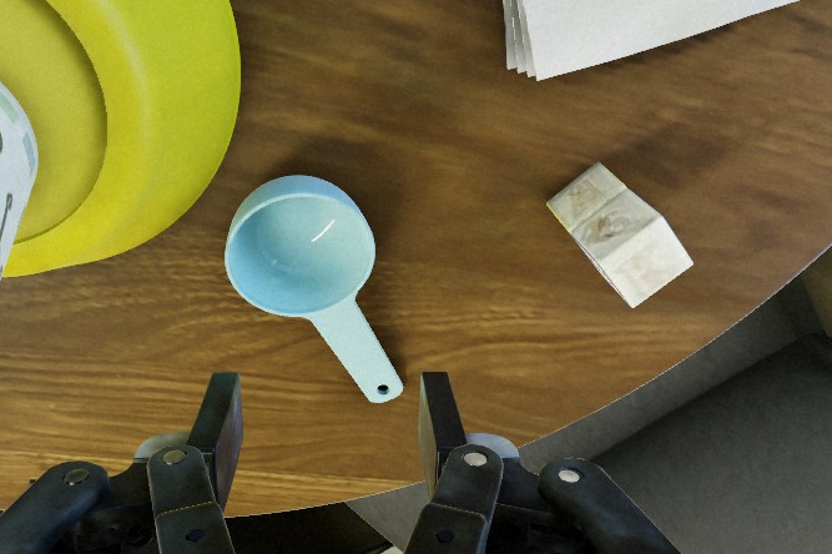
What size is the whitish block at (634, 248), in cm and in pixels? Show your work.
Real span ≈ 4.0 cm
Endpoints: (602, 207), (663, 285)
Span in the image = √((663 − 602)² + (285 − 207)²) = 99 px
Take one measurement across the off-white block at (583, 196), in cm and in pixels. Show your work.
Real span ≈ 2.9 cm
Endpoints: (557, 218), (612, 174)
Span in the image = √((612 − 557)² + (218 − 174)²) = 70 px
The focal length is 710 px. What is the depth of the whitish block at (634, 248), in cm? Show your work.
Distance = focal length × real span ÷ span in the image = 710 × 4.0 ÷ 99 = 28.7 cm
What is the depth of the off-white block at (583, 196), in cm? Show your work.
Distance = focal length × real span ÷ span in the image = 710 × 2.9 ÷ 70 = 29.4 cm
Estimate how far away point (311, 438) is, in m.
0.383
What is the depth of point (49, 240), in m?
0.239
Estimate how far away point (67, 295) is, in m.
0.321
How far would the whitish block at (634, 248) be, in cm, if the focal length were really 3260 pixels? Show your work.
Distance = focal length × real span ÷ span in the image = 3260 × 4.0 ÷ 99 = 131.7 cm
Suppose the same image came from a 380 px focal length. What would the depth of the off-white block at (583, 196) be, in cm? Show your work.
Distance = focal length × real span ÷ span in the image = 380 × 2.9 ÷ 70 = 15.7 cm
